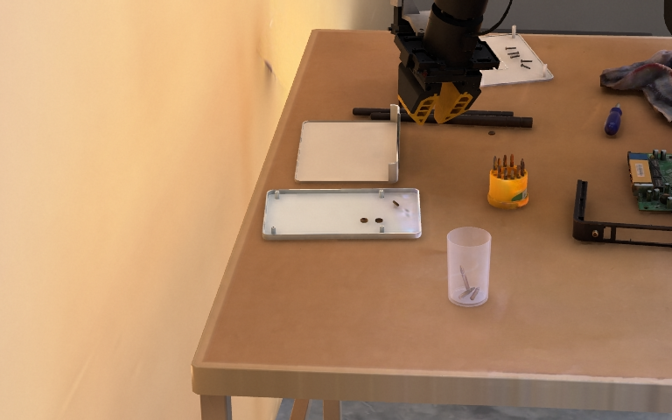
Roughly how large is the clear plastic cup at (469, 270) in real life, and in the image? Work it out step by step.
True size ≈ 8.0 cm
Edge pixels: (469, 226), (469, 307)
Size in pixels = 307 − 226 = 81 px
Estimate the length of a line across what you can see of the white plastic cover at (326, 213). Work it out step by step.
True size ≈ 17.0 cm
Edge pixels: (264, 214), (419, 213)
Size in pixels = √((419 − 264)² + (214 − 213)²) = 155 px
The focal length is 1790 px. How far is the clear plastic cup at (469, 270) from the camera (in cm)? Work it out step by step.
Depth = focal length × true size / size in pixels = 1790 × 8.0 / 81 = 176.8 cm
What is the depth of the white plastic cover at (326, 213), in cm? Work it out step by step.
Depth = focal length × true size / size in pixels = 1790 × 17.0 / 155 = 196.3 cm
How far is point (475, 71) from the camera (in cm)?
195.3
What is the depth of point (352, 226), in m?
1.93
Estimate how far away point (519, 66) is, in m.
2.33
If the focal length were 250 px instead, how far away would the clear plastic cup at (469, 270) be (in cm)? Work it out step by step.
Depth = focal length × true size / size in pixels = 250 × 8.0 / 81 = 24.7 cm
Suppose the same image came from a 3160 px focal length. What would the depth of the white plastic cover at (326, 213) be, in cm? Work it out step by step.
Depth = focal length × true size / size in pixels = 3160 × 17.0 / 155 = 346.6 cm
